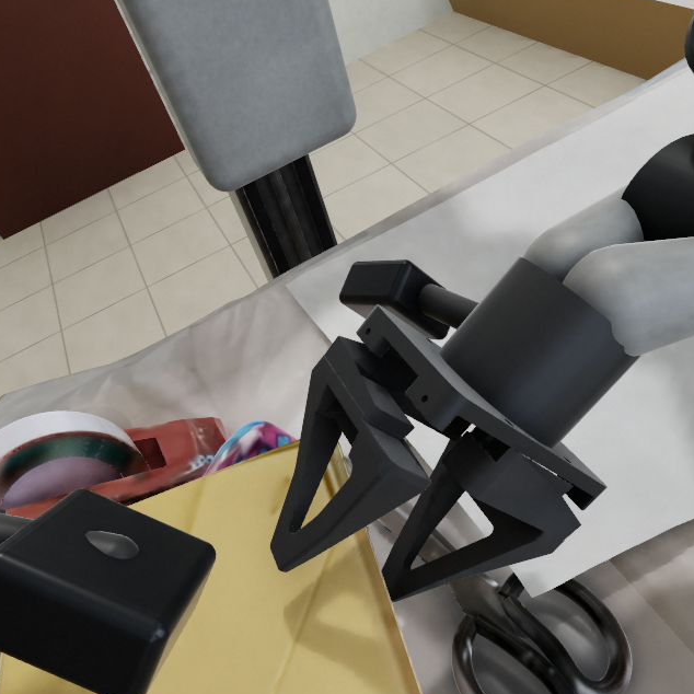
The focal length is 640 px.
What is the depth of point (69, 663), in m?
0.133
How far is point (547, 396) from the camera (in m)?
0.214
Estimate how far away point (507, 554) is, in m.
0.257
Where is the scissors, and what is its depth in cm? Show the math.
Position in the image: (559, 674)
Endpoints: (452, 668), (631, 658)
Apparent span = √((631 - 452)² + (668 - 658)²) = 179 px
True span ≈ 8.4 cm
Depth = focal length × true span / apparent span = 640 × 8.4 / 179 = 30.0 cm
